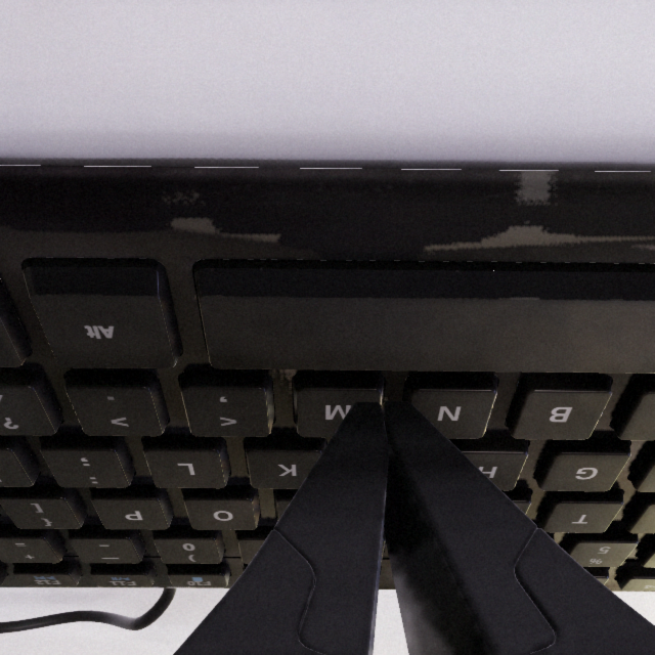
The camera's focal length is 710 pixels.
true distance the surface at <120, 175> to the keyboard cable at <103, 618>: 22 centimetres
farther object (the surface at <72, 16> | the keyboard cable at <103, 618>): The keyboard cable at <103, 618>
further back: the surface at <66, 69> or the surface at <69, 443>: The surface at <69, 443>
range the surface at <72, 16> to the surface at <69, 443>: 8 centimetres
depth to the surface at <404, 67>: 9 centimetres
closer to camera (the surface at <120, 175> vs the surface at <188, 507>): The surface at <120, 175>
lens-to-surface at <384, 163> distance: 10 centimetres
